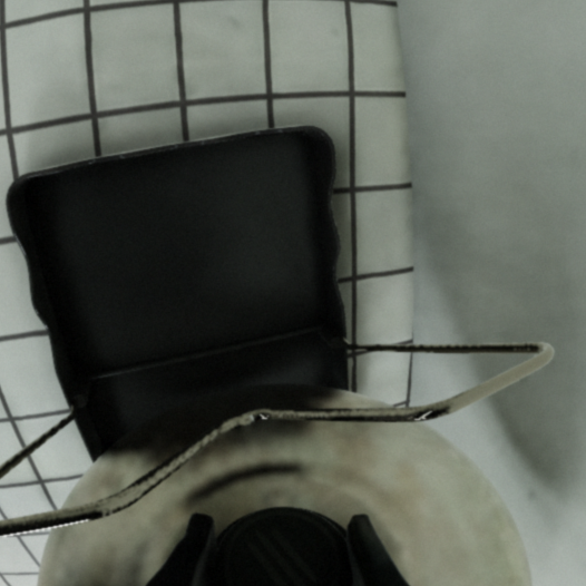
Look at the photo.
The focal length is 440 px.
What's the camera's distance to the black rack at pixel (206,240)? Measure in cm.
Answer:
19.7
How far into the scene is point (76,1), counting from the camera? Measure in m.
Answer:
0.141
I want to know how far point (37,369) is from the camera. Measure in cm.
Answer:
19.4
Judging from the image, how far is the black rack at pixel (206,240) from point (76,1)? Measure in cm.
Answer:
12.4
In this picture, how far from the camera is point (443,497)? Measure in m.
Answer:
0.146
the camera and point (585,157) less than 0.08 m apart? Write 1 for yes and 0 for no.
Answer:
0
